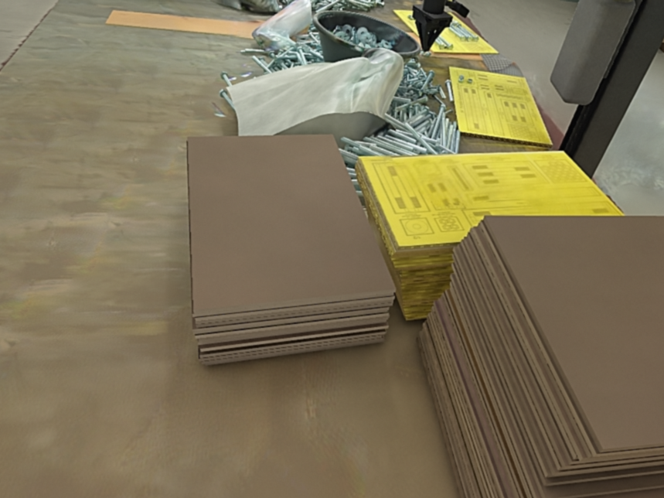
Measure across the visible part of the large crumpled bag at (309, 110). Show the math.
True span ≈ 33.8 cm
Endpoints: (238, 128), (398, 88)
Span in the image = √((398 − 238)² + (128 − 88)²) = 165 px
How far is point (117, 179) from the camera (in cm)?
87.7
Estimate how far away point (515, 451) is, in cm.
46.8
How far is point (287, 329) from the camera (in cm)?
62.3
